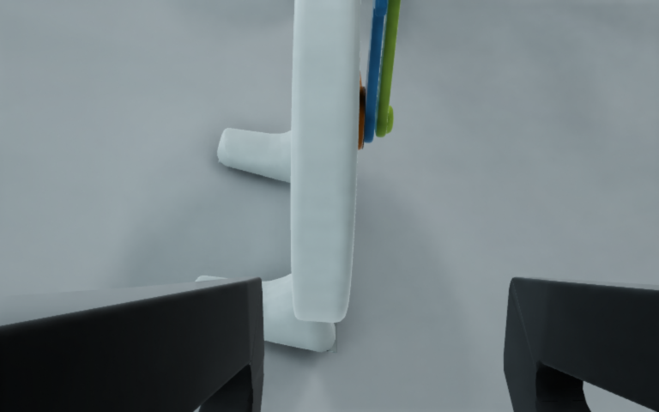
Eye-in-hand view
Measure how much further back the point at <48, 291> is relative to the white teaching clock at <310, 160>. Reply in plain English.
=> I'd say 3.7 cm.
From where this photo was taken, how far away is the point at <153, 51>? Reply in plain English.
=> 23.0 cm from the camera.
How far does the camera sit from the point at <278, 275>? Reply in plain English.
=> Its depth is about 18.1 cm.
Quick one: depth of the point at <541, 333>? Reply in plain English.
=> 8.1 cm from the camera.
